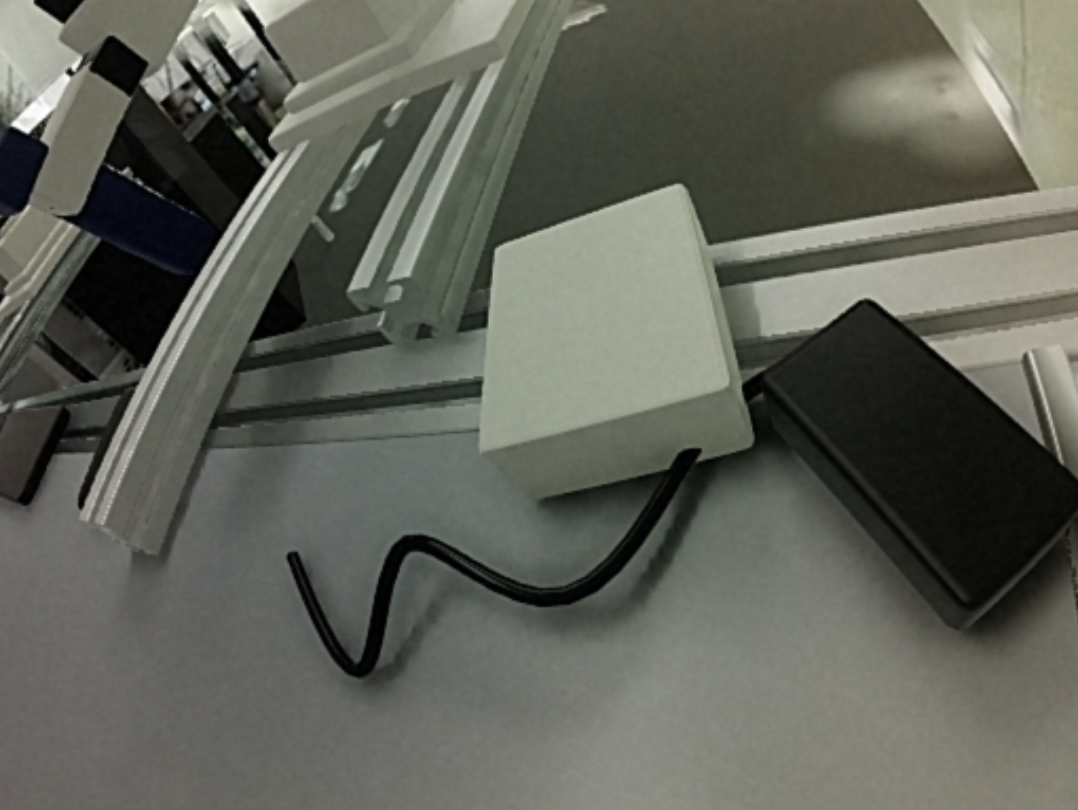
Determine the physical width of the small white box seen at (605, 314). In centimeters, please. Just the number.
6.0
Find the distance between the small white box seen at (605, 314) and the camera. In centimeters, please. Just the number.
15.3
